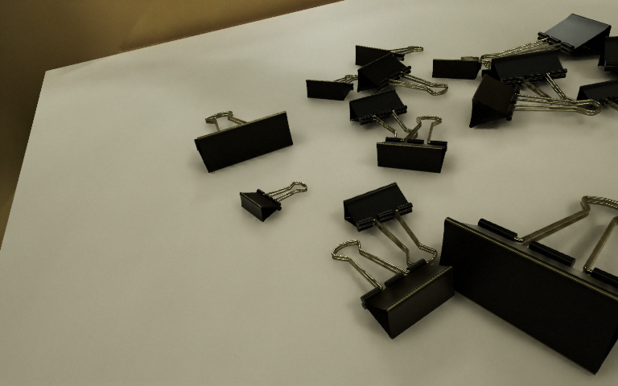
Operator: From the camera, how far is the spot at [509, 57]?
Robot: ~10.9 inches.
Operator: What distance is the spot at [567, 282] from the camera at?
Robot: ~4.2 inches.
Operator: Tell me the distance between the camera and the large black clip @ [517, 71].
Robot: ~10.7 inches.
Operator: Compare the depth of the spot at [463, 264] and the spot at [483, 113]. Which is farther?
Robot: The spot at [483, 113].
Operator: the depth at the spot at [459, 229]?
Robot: ~5.0 inches.
